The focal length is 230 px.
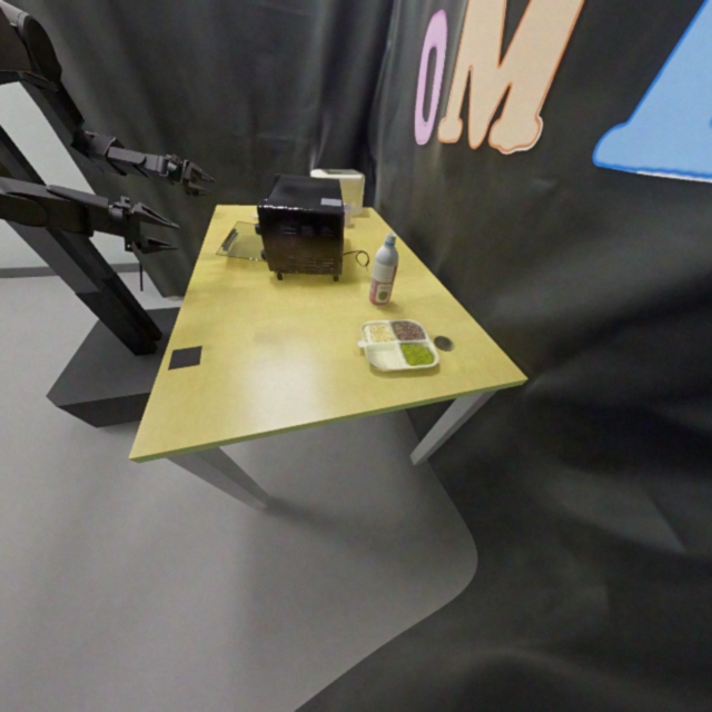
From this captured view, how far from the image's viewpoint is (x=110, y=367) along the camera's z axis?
40.99 inches

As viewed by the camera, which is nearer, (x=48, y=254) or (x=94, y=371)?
(x=48, y=254)

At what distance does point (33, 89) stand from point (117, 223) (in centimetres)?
68.3

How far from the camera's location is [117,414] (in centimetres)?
102.9

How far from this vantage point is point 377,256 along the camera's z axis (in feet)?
1.928

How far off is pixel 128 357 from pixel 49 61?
97.3 centimetres

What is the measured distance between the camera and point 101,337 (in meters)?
1.150

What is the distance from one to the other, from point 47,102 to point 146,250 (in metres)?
0.710

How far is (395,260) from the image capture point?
1.916 ft

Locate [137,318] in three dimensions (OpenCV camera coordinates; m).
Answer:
(-1.015, -0.173, 1.056)

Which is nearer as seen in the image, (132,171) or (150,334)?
(132,171)

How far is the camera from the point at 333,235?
2.101 feet

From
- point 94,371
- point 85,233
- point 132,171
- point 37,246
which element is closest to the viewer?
point 85,233

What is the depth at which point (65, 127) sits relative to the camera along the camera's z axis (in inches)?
30.38

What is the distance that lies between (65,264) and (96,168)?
1.611 feet

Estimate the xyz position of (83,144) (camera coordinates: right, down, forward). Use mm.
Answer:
(-1042, -812, 871)

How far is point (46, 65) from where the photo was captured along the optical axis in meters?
0.630
